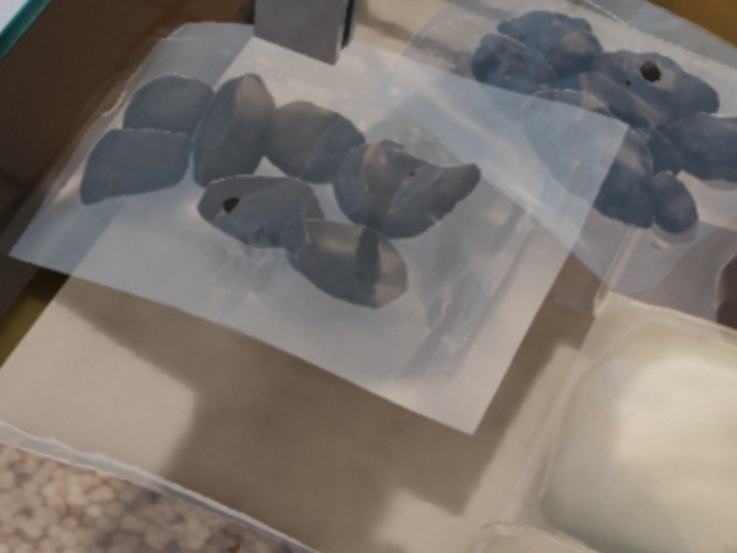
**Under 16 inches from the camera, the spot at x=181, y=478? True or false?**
false

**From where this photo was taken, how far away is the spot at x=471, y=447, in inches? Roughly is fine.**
27 inches

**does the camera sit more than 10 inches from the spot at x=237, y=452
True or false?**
true

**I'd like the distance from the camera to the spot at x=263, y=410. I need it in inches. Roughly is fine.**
27 inches

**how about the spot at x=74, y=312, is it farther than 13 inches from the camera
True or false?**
true

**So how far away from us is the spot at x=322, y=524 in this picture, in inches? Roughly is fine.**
26 inches

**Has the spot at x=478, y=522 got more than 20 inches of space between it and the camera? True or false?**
true

